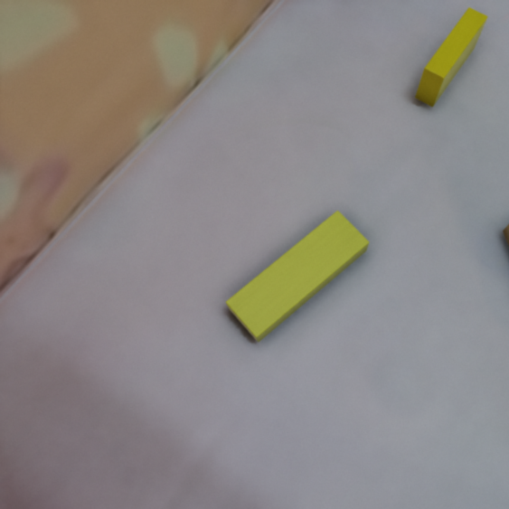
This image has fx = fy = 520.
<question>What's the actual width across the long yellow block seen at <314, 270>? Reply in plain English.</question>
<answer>A gripper closing on the long yellow block seen at <314, 270> needs an opening of about 3.1 centimeters.</answer>
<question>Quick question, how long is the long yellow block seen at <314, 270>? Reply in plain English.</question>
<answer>Based on the photo, the length of the long yellow block seen at <314, 270> is estimated at 8.9 centimeters.</answer>
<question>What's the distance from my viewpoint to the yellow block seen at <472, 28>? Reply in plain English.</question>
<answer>The camera is separated from the yellow block seen at <472, 28> by 33.7 centimeters.</answer>
